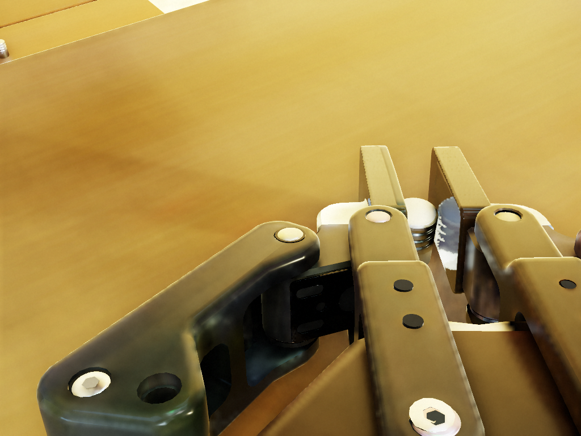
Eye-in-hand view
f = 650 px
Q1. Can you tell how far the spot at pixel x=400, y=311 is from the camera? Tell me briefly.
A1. It's 9.4 centimeters away.

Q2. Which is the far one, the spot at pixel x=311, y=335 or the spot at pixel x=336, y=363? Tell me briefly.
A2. The spot at pixel x=311, y=335 is more distant.

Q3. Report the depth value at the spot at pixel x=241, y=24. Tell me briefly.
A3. It's about 26.6 centimeters away.

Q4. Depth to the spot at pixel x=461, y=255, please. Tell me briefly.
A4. Around 13.9 centimeters.

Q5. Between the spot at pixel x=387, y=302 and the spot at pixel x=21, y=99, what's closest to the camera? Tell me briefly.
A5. That would be the spot at pixel x=387, y=302.

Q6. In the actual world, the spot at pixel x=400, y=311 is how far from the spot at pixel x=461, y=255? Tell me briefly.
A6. roughly 5.1 centimeters

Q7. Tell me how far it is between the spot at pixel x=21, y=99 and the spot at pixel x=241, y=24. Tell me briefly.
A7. About 9.2 centimeters, straight-line.

